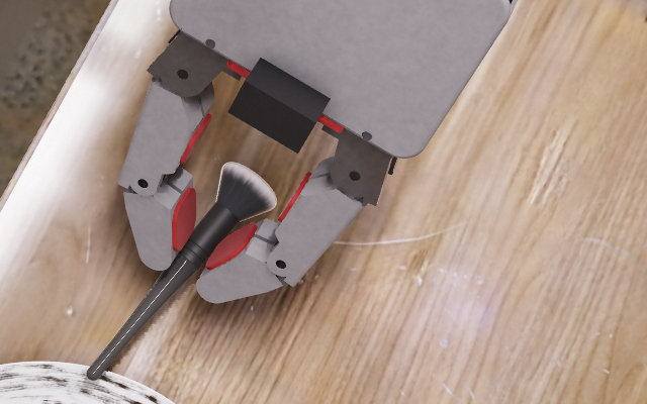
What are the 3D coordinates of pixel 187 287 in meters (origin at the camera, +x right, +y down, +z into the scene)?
(-0.079, 0.050, 1.045)

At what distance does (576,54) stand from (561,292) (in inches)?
6.05

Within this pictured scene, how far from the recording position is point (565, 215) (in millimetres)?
1114

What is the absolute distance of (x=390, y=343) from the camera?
1.07 m

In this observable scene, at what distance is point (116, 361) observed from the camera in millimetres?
1027

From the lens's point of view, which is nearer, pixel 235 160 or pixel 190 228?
pixel 190 228

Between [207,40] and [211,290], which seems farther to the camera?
[211,290]

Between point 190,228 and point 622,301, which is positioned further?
point 622,301

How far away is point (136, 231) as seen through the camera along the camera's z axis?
3.200 feet

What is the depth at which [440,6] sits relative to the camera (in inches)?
32.81

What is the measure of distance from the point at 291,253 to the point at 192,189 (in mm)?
73

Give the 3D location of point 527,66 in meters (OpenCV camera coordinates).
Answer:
(0.128, -0.085, 1.126)

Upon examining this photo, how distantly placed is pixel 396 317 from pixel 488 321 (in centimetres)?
5.8

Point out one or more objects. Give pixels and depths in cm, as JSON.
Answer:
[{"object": "black makeup brush", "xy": [259, 198], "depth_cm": 100.7}]

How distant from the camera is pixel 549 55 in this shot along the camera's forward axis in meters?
1.13

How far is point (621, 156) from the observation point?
1.13m

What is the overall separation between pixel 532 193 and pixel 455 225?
5.5 centimetres

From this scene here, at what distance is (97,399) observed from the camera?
1.01 m
